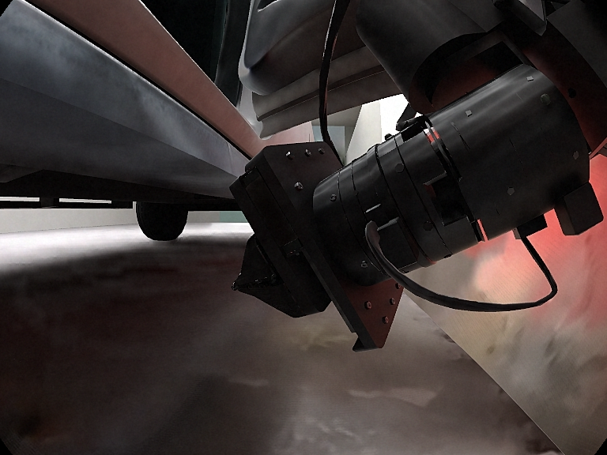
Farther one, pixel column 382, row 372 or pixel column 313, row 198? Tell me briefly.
Farther: pixel column 382, row 372
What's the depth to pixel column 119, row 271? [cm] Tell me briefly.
About 107.3 cm from the camera.
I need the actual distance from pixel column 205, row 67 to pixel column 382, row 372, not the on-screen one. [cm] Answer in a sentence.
It's about 108.6 cm.
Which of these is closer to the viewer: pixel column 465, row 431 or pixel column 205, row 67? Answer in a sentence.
The nearer one is pixel column 465, row 431.
